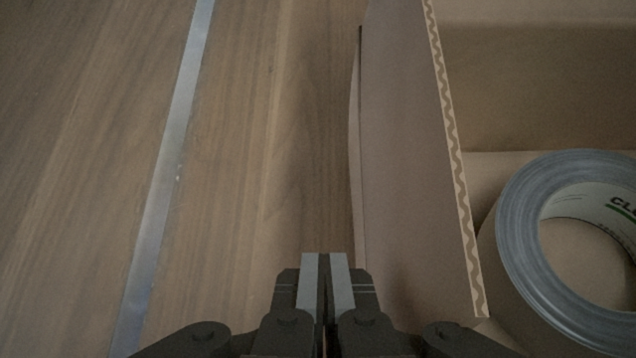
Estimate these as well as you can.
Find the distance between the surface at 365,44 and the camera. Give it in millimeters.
approximately 277 mm
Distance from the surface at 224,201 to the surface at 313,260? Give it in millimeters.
approximately 252 mm
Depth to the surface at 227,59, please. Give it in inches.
approximately 18.4 in
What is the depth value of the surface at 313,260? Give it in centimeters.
approximately 15.2 cm
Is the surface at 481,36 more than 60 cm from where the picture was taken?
no
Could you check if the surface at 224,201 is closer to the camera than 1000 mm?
yes
